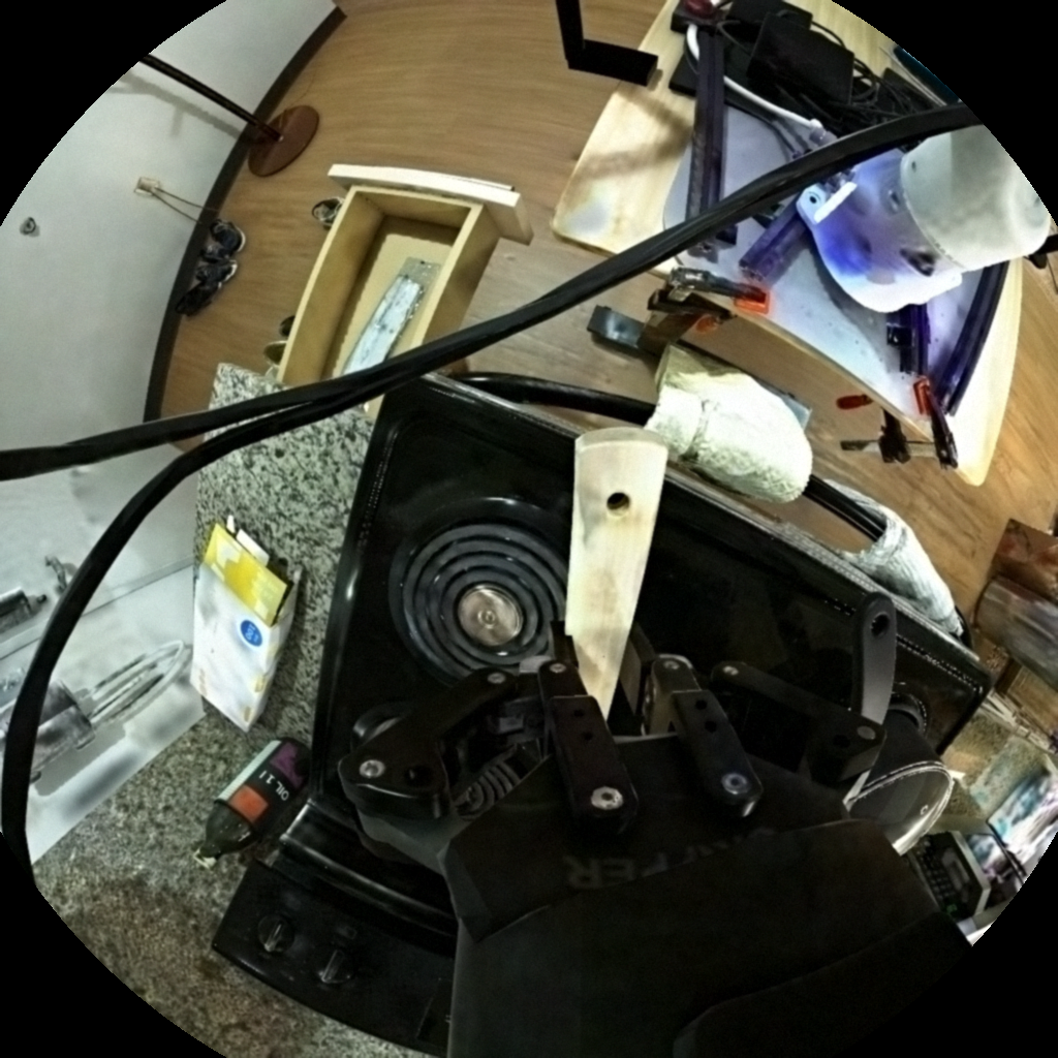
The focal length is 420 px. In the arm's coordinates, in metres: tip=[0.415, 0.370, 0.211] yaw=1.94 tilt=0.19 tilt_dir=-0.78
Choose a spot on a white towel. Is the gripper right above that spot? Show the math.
White towel: pixel (901, 563)
Going straight down, the gripper lands at: (595, 540)
Gap right in the image: about 0.336 m
Gap up in the image: about -0.022 m
Image right, in the arm's axes = (cos(yaw), sin(yaw)) = (cos(1.94), sin(1.94)) = (-0.361, 0.933)
Image up, in the arm's axes = (-sin(yaw), cos(yaw)) = (-0.933, -0.361)
Move = gap right * image right + gap up * image up = 0.336 * (-0.361, 0.933) + (-0.022) * (-0.933, -0.361) = (-0.101, 0.321) m
Target = tip + move = (0.415, 0.370) + (-0.101, 0.321) = (0.314, 0.691) m
Length of the move = sqrt((-0.101)^2 + 0.321^2) = 0.337 m
Lined up (within 0.02 m)? 0.337 >= 0.02, so no
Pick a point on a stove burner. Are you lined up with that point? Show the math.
Stove burner: pixel (490, 623)
Going straight down, the gripper lands at: (595, 540)
Gap right in the image: about -0.079 m
Gap up in the image: about -0.070 m
Image right, in the arm's axes = (cos(yaw), sin(yaw)) = (cos(1.94), sin(1.94)) = (-0.361, 0.933)
Image up, in the arm's axes = (-sin(yaw), cos(yaw)) = (-0.933, -0.361)
Move = gap right * image right + gap up * image up = -0.079 * (-0.361, 0.933) + (-0.070) * (-0.933, -0.361) = (0.094, -0.048) m
Target = tip + move = (0.415, 0.370) + (0.094, -0.048) = (0.509, 0.322) m
Length of the move = sqrt(0.094^2 + (-0.048)^2) = 0.106 m
Lined up (within 0.02 m)? 0.106 >= 0.02, so no
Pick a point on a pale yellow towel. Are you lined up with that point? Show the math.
Pale yellow towel: pixel (725, 454)
Going straight down, the gripper lands at: (595, 540)
Gap right in the image: about 0.110 m
Gap up in the image: about 0.068 m
Image right, in the arm's axes = (cos(yaw), sin(yaw)) = (cos(1.94), sin(1.94)) = (-0.361, 0.933)
Image up, in the arm's axes = (-sin(yaw), cos(yaw)) = (-0.933, -0.361)
Move = gap right * image right + gap up * image up = 0.110 * (-0.361, 0.933) + 0.068 * (-0.933, -0.361) = (-0.103, 0.078) m
Target = tip + move = (0.415, 0.370) + (-0.103, 0.078) = (0.312, 0.448) m
Length of the move = sqrt((-0.103)^2 + 0.078^2) = 0.129 m
Lined up (within 0.02 m)? 0.129 >= 0.02, so no
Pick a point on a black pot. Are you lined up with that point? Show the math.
Black pot: pixel (913, 748)
Going straight down, the gripper lands at: (595, 540)
Gap right in the image: about 0.307 m
Gap up in the image: about -0.148 m
Image right, in the arm's axes = (cos(yaw), sin(yaw)) = (cos(1.94), sin(1.94)) = (-0.361, 0.933)
Image up, in the arm's axes = (-sin(yaw), cos(yaw)) = (-0.933, -0.361)
Move = gap right * image right + gap up * image up = 0.307 * (-0.361, 0.933) + (-0.148) * (-0.933, -0.361) = (0.027, 0.340) m
Target = tip + move = (0.415, 0.370) + (0.027, 0.340) = (0.442, 0.710) m
Length of the move = sqrt(0.027^2 + 0.340^2) = 0.341 m
Lined up (within 0.02 m)? 0.341 >= 0.02, so no
